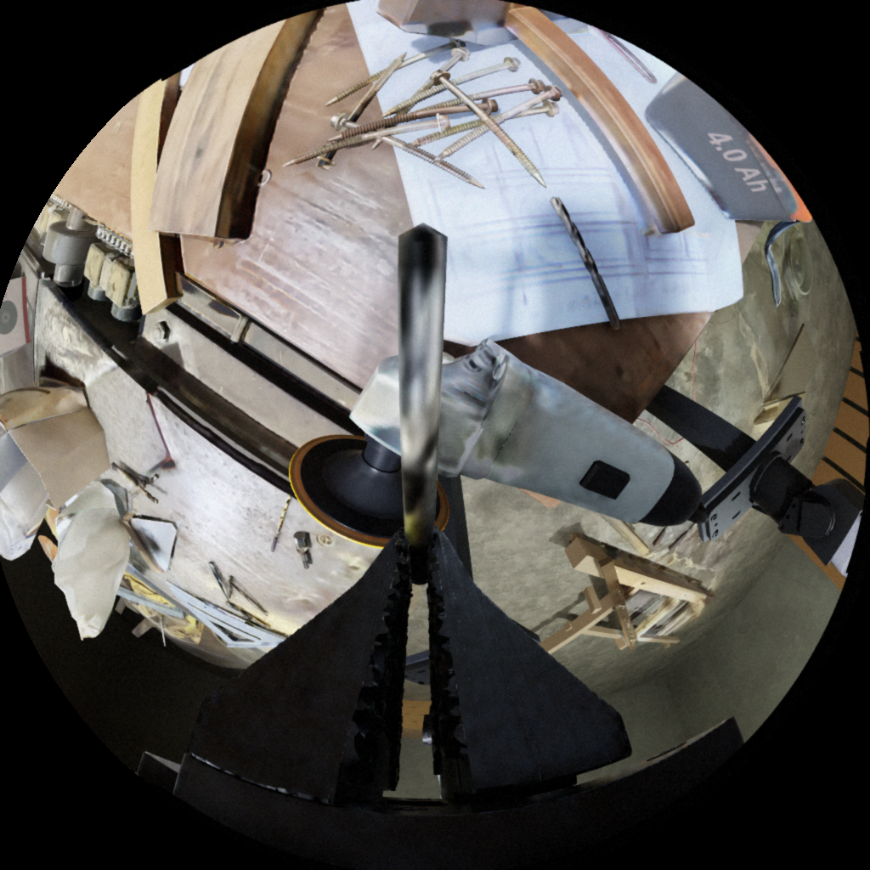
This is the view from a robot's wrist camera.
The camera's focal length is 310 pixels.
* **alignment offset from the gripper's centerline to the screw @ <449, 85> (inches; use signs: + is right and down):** [0.5, -8.2]
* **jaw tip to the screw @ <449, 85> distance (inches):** 9.0
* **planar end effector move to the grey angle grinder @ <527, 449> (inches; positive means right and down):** [1.8, -0.3]
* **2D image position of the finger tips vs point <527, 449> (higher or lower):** lower
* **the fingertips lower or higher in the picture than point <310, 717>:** higher
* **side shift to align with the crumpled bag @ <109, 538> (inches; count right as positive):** -16.3
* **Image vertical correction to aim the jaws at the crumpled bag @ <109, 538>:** down
